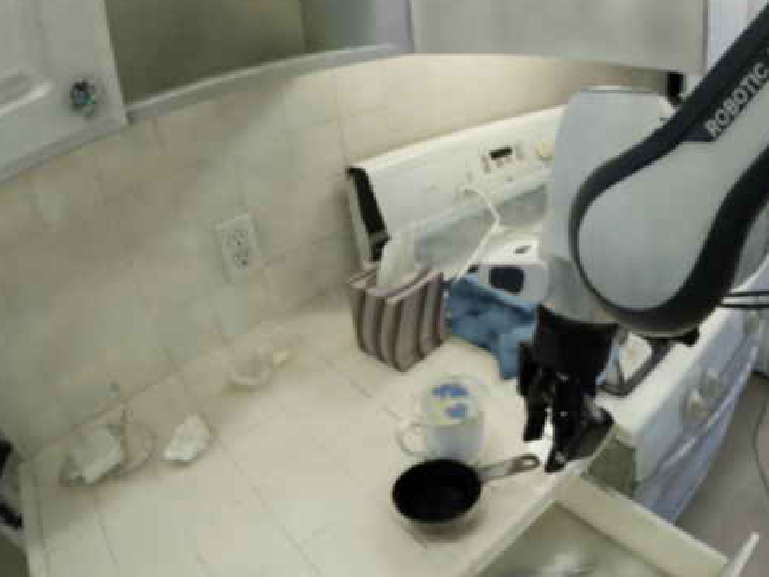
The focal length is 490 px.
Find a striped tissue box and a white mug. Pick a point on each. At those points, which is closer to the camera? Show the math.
Striped tissue box: at (411, 334), depth ≈ 74.4 cm
White mug: at (450, 411), depth ≈ 62.6 cm
Compare the depths: 62.6 < 74.4
Answer: white mug
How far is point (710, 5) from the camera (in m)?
1.027
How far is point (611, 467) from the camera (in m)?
0.693
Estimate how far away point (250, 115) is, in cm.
72.2
